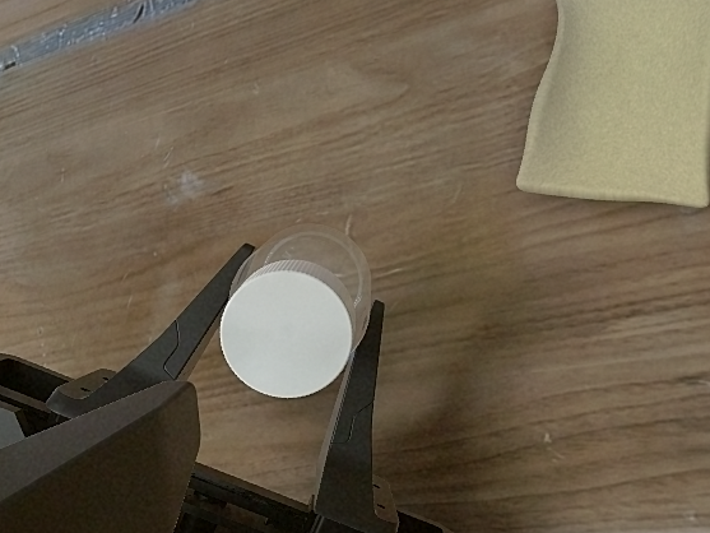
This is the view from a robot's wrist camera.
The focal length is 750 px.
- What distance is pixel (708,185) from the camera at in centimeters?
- Depth: 28.5 cm.
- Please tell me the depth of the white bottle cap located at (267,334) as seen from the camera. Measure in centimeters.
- About 21.2 cm from the camera.
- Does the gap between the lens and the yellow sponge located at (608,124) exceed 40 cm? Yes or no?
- No.
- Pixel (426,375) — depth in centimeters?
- That's 33.7 cm.
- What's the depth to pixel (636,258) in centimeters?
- Roughly 30.2 cm.
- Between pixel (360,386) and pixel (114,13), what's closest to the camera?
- Pixel (360,386) sits closer.
